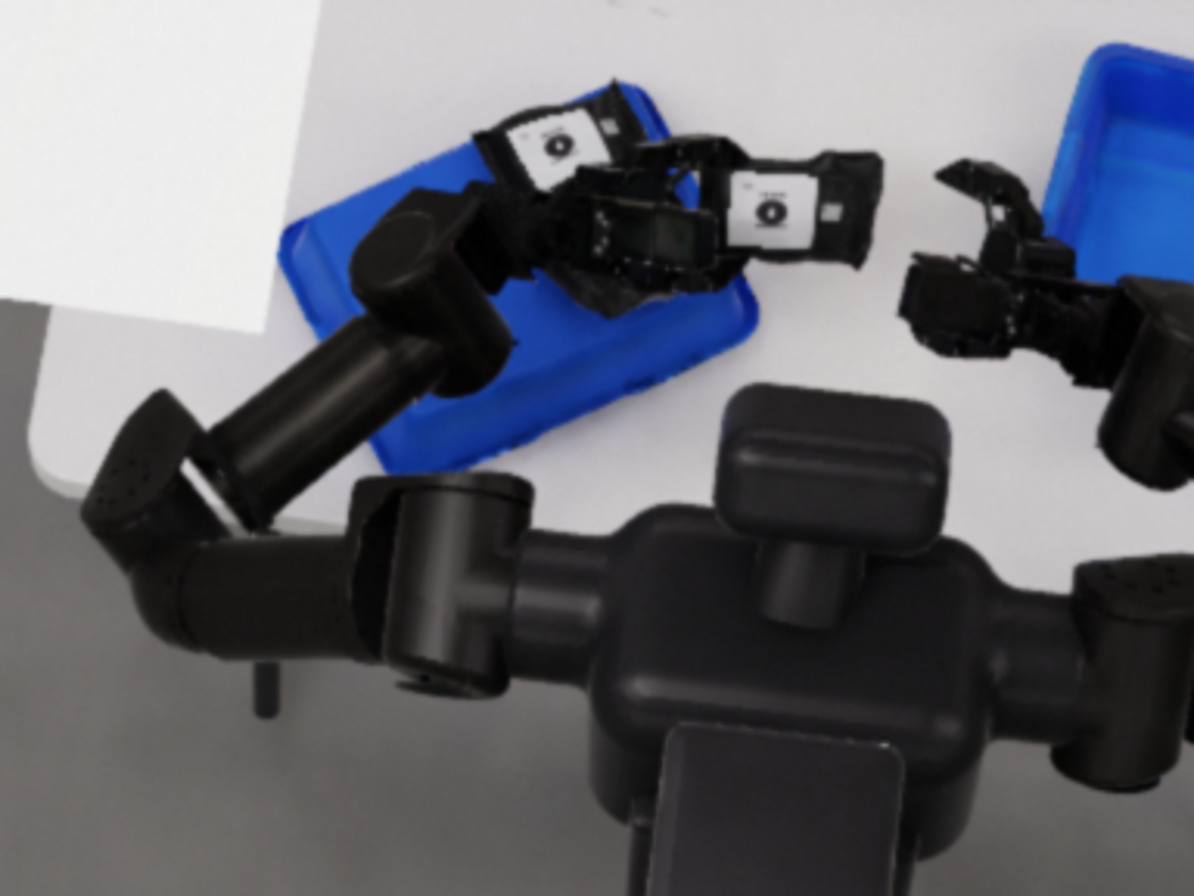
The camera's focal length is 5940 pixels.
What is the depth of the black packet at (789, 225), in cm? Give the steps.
True size ≈ 7.9 cm
Opposite edges: (789, 159), (789, 264)
Apparent size = 264 - 159 = 105 px
Distance = focal length · true size / apparent size = 5940 · 7.9 / 105 = 446.9 cm
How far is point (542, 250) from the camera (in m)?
4.186
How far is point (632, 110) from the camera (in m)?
4.542
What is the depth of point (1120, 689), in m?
3.847
